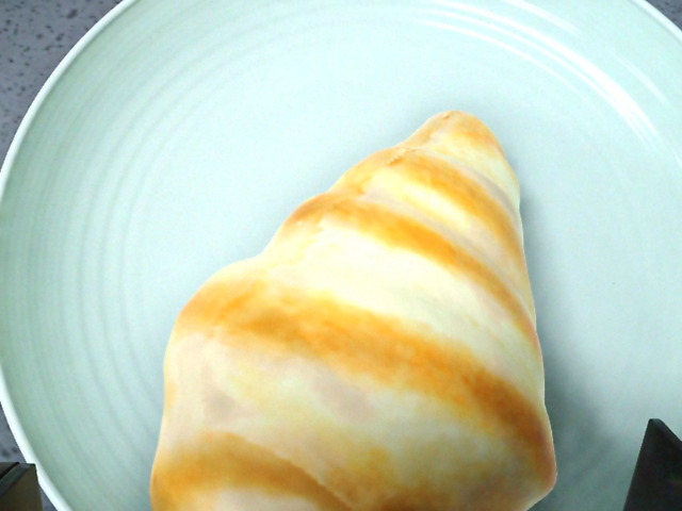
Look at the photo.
- point 672,252 farther than point 361,448 by: 2.8 in.
- point 640,282 z distance from camera: 7.3 in.
- depth reading for point 597,499: 6.3 in.
- distance from camera to point 556,369: 7.0 in.
- point 69,320 distance from viewpoint: 6.9 in.
- camera-to-point 21,210 distance: 6.8 in.
